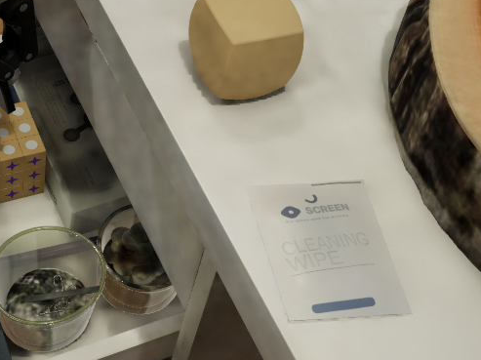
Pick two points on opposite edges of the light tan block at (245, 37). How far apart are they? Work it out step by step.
Real size ≈ 6.7 cm
Edge pixels: (191, 51), (301, 24)
Apparent size = √((301 - 191)² + (51 - 24)²) = 113 px
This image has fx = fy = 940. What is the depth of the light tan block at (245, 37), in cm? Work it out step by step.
Depth = focal length × real size / apparent size = 940 × 6.7 / 113 = 55.7 cm
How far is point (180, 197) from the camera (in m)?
0.53
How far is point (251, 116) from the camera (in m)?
0.54
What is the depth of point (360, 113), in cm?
55.6
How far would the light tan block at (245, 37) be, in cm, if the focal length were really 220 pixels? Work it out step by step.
Depth = focal length × real size / apparent size = 220 × 6.7 / 113 = 13.0 cm
